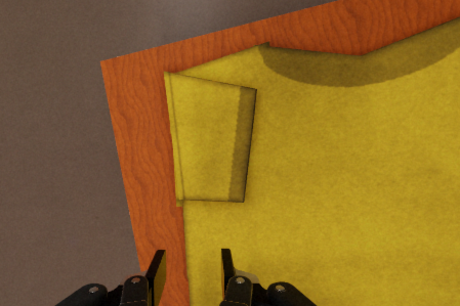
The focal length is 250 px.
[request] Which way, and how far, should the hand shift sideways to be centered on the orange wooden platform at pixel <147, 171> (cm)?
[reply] left 4.9 centimeters
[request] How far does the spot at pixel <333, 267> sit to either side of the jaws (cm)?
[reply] right 11.7 centimeters
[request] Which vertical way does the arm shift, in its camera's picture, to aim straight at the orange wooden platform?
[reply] up
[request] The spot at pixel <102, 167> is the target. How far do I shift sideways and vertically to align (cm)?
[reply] left 14.4 centimeters, up 3.9 centimeters
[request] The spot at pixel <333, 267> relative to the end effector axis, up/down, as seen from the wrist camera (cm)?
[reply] down 2.7 centimeters
